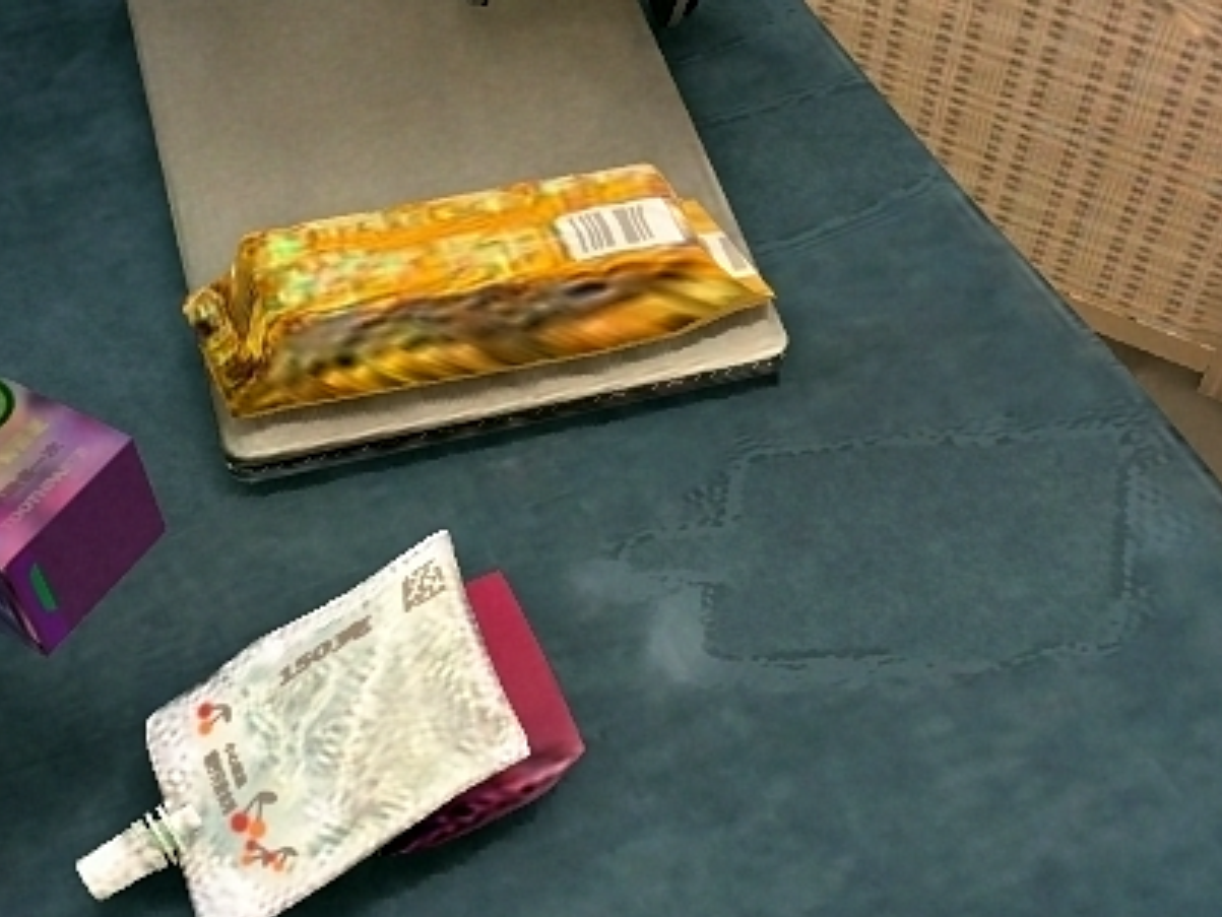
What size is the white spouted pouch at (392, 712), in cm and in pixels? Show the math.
True span ≈ 14.3 cm
Edge pixels: (150, 834), (535, 642)
Apparent span = √((535 - 150)² + (834 - 642)²) = 430 px
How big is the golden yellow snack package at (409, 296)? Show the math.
True span ≈ 20.2 cm
Edge pixels: (197, 335), (727, 238)
Apparent span = √((727 - 197)² + (335 - 238)²) = 539 px
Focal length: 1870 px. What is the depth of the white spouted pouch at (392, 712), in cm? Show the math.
Distance from the camera = focal length × true span / apparent span = 1870 × 14.3 / 430 = 62.2 cm
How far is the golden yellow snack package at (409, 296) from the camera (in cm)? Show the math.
Distance from the camera = focal length × true span / apparent span = 1870 × 20.2 / 539 = 70.1 cm
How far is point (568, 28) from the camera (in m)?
0.79
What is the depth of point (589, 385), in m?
0.69
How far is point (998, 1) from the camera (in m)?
1.48
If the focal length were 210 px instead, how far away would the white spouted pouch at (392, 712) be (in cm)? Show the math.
Distance from the camera = focal length × true span / apparent span = 210 × 14.3 / 430 = 7.0 cm
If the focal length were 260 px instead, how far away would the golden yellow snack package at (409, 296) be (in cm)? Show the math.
Distance from the camera = focal length × true span / apparent span = 260 × 20.2 / 539 = 9.7 cm
